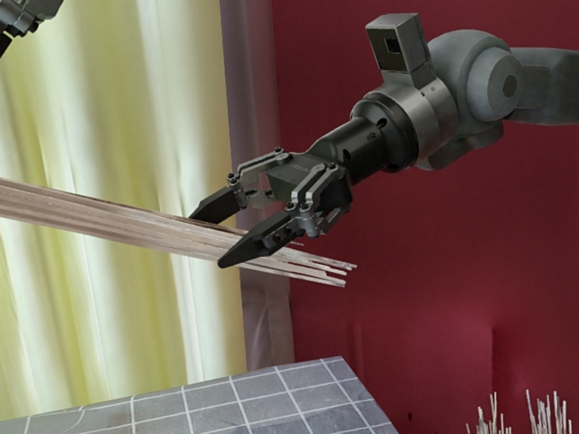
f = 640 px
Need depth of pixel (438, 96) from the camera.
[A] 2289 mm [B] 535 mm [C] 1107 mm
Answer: B
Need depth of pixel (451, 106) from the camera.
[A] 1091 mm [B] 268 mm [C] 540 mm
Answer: C
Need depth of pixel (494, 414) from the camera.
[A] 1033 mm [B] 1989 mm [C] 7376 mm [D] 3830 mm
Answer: A
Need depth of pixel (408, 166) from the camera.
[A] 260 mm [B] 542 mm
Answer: B
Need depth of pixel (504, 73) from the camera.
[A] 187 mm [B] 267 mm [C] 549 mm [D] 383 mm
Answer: C
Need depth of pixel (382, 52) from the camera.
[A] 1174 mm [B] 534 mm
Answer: B
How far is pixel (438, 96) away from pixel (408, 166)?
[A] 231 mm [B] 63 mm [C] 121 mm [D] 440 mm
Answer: B
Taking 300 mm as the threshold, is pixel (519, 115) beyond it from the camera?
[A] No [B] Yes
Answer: B
